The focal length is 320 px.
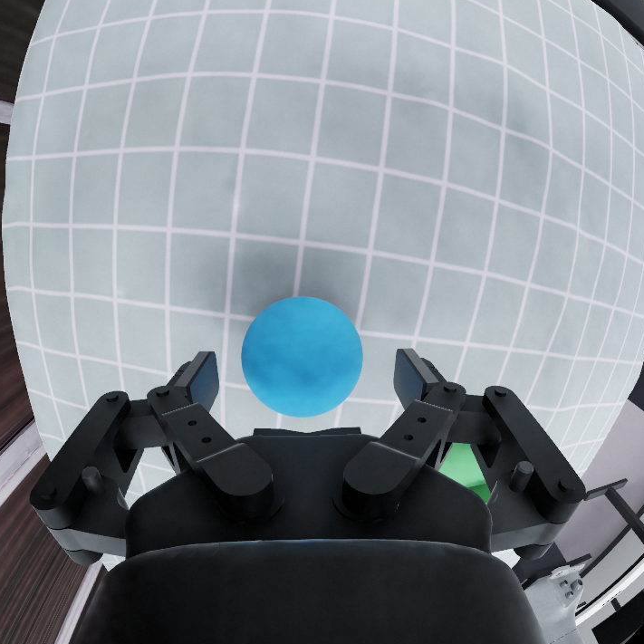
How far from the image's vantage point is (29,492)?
292mm

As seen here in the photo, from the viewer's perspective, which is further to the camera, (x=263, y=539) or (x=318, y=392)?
(x=318, y=392)

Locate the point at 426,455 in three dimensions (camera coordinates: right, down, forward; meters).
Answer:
(0.026, 0.032, 0.071)

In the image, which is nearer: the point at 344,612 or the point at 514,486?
the point at 344,612

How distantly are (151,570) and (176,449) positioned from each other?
6.2cm

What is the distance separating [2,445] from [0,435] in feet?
0.046

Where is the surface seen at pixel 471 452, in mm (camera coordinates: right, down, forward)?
(100, 87, 186)

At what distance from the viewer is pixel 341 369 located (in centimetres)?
13.7

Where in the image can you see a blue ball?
(300, 368)

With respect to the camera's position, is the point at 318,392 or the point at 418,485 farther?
the point at 318,392

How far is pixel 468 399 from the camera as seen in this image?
4.23 inches

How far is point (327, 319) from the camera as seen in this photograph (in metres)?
0.140

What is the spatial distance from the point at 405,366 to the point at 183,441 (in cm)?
9.6

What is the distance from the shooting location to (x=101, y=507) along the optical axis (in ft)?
0.188

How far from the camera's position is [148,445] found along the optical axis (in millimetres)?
98

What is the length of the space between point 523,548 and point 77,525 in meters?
0.113

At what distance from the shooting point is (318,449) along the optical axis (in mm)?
80

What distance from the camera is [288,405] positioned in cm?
13.7
